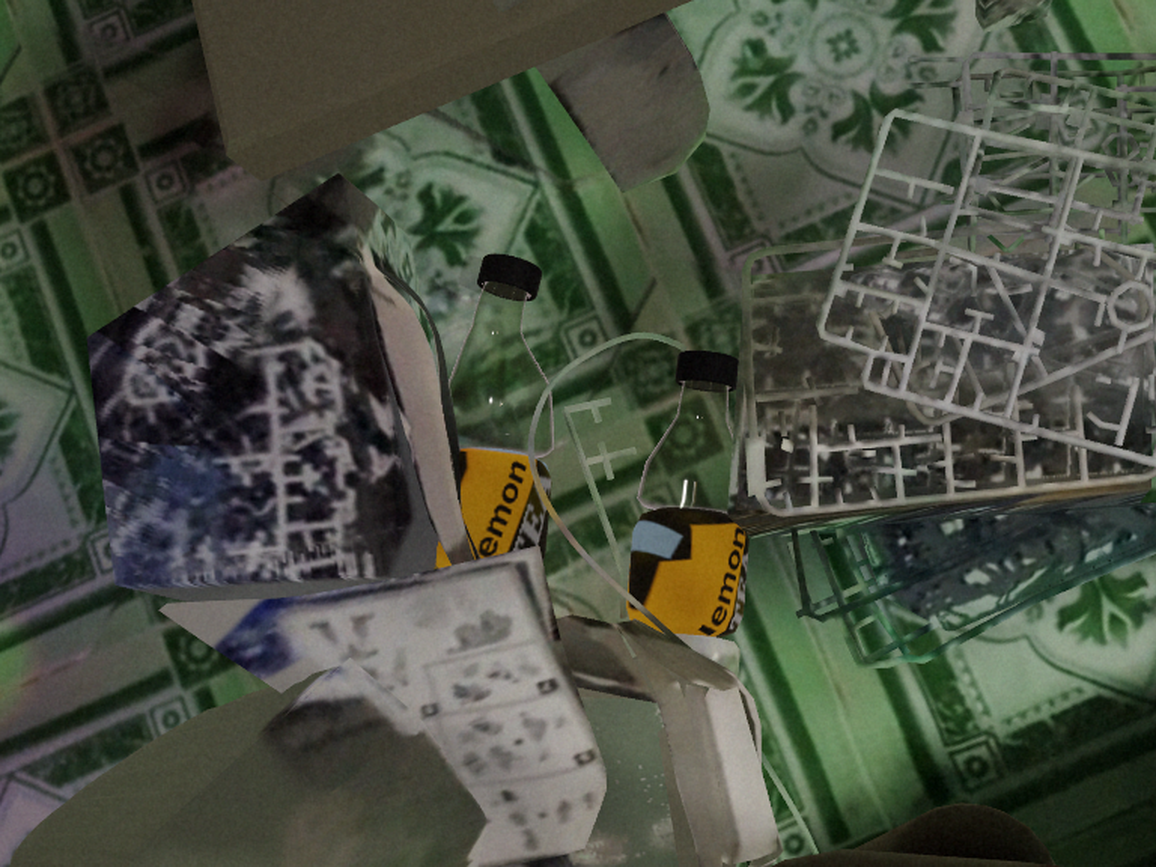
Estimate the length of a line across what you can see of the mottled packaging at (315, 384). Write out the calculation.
Physical size ≈ 19.2 cm
Endpoints: (96, 423), (445, 362)
Apparent size = √((445 - 96)² + (423 - 362)²) = 354 px
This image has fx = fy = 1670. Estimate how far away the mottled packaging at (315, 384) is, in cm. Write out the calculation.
Depth = focal length · physical size / apparent size = 1670 · 19.2 / 354 = 90.6 cm
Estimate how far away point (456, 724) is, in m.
0.859
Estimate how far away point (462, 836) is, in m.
0.808
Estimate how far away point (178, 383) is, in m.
0.924
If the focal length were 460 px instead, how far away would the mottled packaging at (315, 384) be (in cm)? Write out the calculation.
Depth = focal length · physical size / apparent size = 460 · 19.2 / 354 = 24.9 cm
